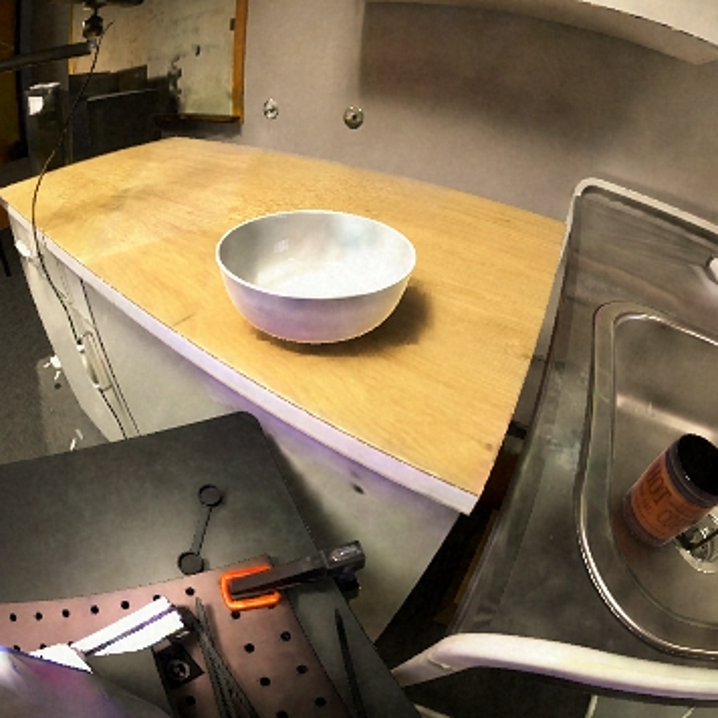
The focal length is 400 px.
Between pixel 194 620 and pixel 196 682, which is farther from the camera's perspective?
pixel 194 620

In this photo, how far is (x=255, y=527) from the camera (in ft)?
0.95

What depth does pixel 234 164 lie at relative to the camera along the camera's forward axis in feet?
2.61

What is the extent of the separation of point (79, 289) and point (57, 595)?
487 millimetres

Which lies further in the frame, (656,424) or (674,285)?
(674,285)

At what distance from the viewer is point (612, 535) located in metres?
0.21

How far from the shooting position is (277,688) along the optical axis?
0.614 ft

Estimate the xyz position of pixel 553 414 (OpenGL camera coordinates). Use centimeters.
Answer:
(15.7, -4.9, -29.5)

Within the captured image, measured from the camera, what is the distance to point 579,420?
290mm

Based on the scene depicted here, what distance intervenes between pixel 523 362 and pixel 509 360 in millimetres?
14

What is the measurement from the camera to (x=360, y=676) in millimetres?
207

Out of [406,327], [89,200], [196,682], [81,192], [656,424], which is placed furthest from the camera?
[81,192]

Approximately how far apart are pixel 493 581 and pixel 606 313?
0.37m

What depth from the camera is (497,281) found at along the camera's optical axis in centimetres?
45.1

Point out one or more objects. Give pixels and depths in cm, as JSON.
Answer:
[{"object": "white bowl", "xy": [347, 283], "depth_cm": 40.1}, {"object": "white box", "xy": [714, 269], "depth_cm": 59.3}]

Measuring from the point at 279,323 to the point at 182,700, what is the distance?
280mm

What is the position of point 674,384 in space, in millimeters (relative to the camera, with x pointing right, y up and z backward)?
(458, -54, -452)

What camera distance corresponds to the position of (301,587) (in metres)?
0.26
